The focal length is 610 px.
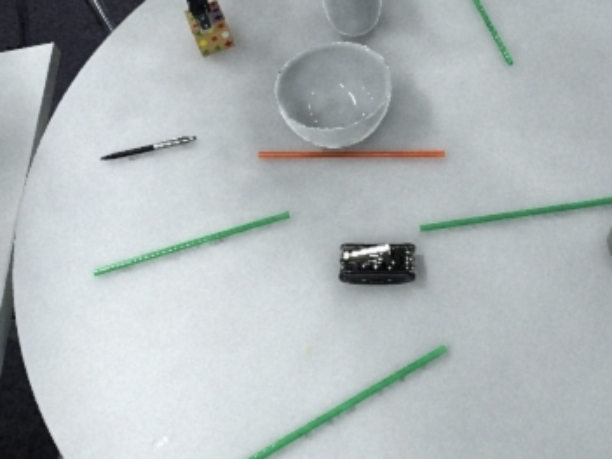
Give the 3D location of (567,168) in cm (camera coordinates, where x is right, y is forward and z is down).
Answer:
(32.8, 74.2, -7.6)

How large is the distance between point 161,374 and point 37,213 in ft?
1.013

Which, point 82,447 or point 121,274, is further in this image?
point 121,274

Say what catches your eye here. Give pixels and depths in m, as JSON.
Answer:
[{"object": "white mug", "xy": [358, 16], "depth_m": 0.875}, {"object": "white bowl", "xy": [346, 86], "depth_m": 0.848}, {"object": "green stick", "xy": [389, 381], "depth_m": 0.644}]

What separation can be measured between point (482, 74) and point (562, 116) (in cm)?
12.9

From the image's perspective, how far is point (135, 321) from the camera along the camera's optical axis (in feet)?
2.434

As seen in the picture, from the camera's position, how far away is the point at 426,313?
2.236 ft

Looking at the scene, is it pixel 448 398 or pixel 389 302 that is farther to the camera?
pixel 389 302

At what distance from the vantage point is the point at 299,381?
0.670 meters

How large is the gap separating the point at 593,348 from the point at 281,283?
348 millimetres

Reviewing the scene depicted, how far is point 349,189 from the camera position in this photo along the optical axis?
784mm

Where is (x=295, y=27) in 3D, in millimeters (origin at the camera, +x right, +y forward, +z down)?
(-15, 961, -324)

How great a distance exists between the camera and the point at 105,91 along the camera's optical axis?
0.956m

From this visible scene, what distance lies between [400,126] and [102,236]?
16.43 inches

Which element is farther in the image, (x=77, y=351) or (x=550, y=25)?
(x=550, y=25)

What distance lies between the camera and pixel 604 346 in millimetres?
628

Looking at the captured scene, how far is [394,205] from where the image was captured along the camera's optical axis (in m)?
0.760

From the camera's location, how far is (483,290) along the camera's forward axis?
68.2 cm
